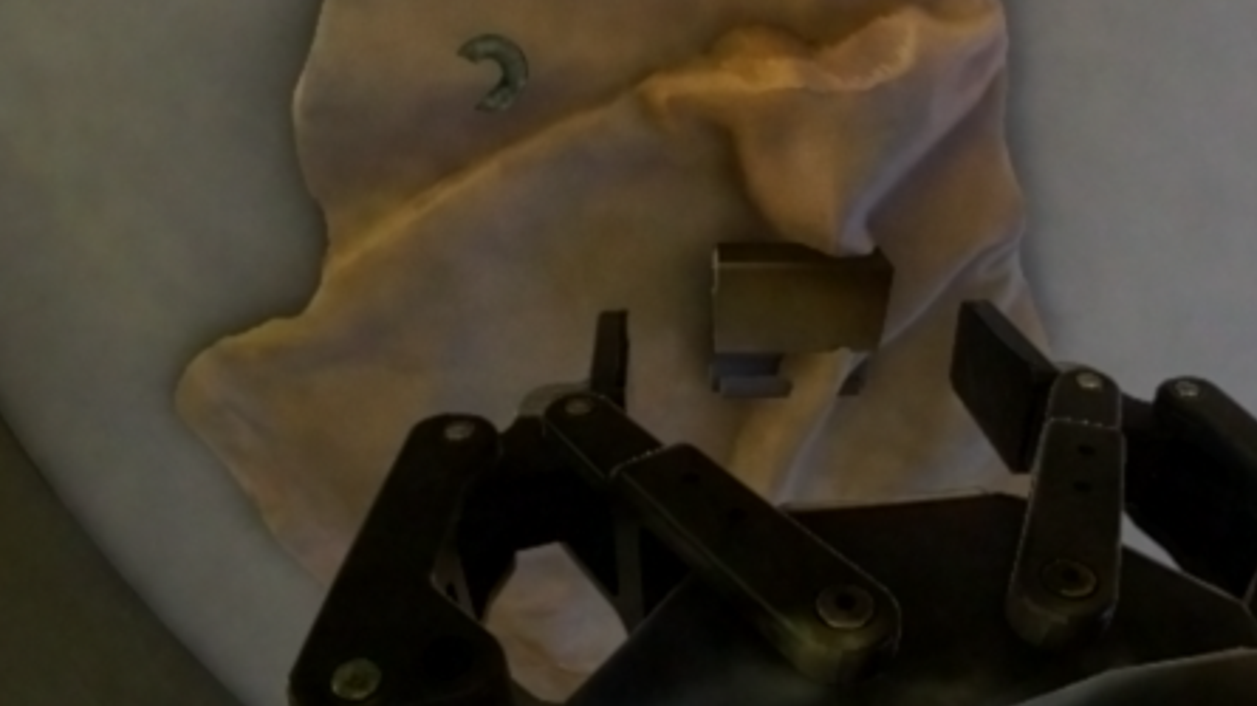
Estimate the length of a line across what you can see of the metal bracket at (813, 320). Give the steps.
True size ≈ 4.3 cm
Endpoints: (712, 320), (883, 320)
Apparent size = 883 - 712 = 171 px
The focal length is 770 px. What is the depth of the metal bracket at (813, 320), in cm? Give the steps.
Depth = focal length × true size / apparent size = 770 × 4.3 / 171 = 19.4 cm
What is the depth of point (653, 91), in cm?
17.5
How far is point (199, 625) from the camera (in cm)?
26.6
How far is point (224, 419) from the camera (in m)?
0.22
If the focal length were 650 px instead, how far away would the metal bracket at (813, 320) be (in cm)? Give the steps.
Depth = focal length × true size / apparent size = 650 × 4.3 / 171 = 16.3 cm
